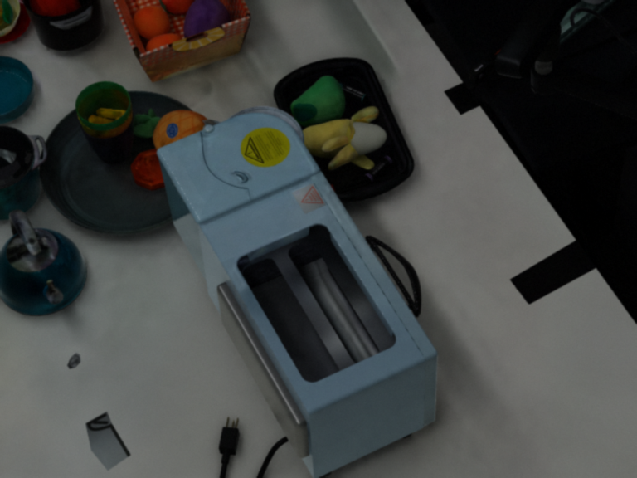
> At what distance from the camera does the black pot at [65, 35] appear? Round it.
I'd estimate 2.7 metres.
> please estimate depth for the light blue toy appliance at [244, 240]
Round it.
Approximately 2.3 metres.
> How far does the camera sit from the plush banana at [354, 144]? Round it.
It's about 2.6 metres away.
